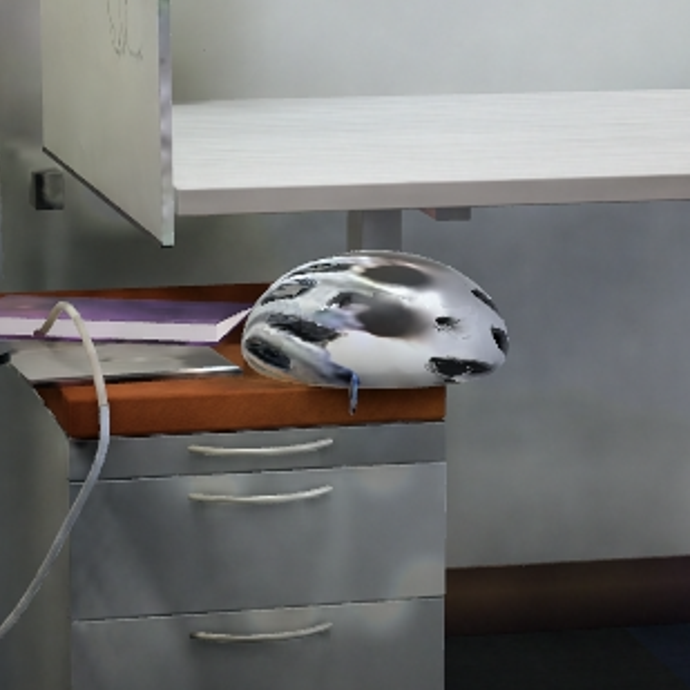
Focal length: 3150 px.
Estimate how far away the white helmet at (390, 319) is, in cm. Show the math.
Real size ≈ 25.1 cm
Opposite edges: (246, 361), (486, 293)
Size in the image = √((486 − 246)² + (361 − 293)²) = 249 px
Depth = focal length × real size / size in the image = 3150 × 25.1 / 249 = 317.5 cm
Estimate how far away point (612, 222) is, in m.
4.162
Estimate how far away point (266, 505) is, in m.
3.108
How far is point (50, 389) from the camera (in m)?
3.149
